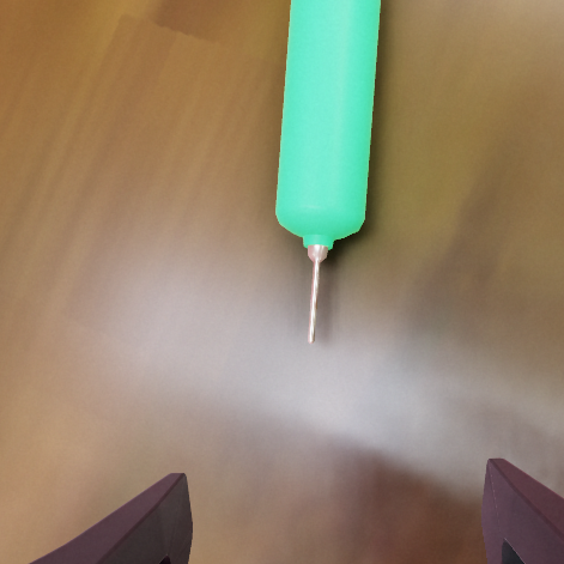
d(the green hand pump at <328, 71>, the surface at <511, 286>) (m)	0.09
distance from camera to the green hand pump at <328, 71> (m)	0.20
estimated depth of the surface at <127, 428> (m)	0.23
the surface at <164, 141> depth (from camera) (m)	0.24
